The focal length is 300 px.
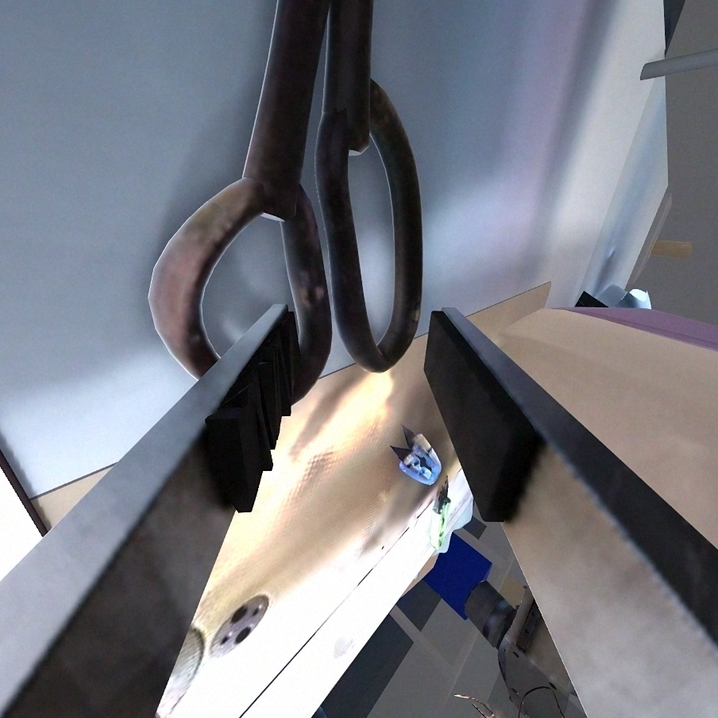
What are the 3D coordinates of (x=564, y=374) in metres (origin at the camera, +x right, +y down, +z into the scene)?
(0.142, 0.009, 0.210)

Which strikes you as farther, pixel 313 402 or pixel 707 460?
pixel 707 460

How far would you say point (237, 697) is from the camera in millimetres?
151

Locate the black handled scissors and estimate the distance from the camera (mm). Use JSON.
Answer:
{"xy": [364, 106], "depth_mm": 70}

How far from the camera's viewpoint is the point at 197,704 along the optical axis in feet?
0.423

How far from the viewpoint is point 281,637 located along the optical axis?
16.1 centimetres

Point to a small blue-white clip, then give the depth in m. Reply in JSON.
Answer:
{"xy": [422, 449], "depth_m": 0.193}

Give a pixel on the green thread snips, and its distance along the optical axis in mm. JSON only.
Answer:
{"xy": [441, 511], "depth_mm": 282}

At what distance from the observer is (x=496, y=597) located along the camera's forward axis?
0.456 metres

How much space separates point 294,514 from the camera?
131mm

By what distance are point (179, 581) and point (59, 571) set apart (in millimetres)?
14

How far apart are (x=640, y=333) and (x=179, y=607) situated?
36.7 centimetres

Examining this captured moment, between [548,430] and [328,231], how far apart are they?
7.2 cm

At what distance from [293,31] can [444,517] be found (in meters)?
0.341

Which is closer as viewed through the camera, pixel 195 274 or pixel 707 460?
pixel 195 274

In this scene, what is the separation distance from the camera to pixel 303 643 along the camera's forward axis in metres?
0.183

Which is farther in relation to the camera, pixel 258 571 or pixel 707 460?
pixel 707 460

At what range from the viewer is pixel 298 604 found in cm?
16.2

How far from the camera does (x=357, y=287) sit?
0.092 metres

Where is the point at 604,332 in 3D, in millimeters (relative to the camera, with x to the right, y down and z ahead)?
(210, -25, 259)
